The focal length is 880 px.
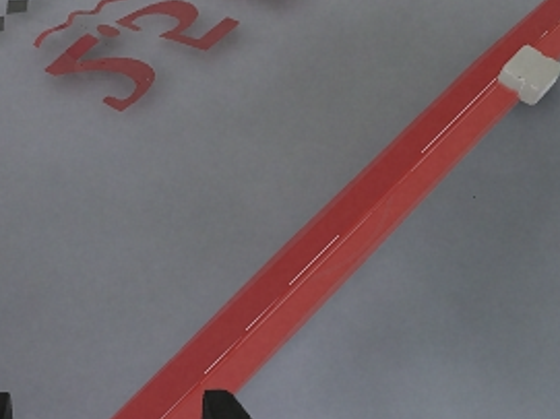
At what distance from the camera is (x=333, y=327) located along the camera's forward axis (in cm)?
19.1

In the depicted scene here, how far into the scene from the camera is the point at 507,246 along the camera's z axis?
0.211 m

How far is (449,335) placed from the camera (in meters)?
0.196

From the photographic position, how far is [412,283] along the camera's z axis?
20.0 cm

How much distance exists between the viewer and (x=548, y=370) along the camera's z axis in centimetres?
19.7

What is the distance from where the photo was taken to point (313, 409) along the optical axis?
0.181m
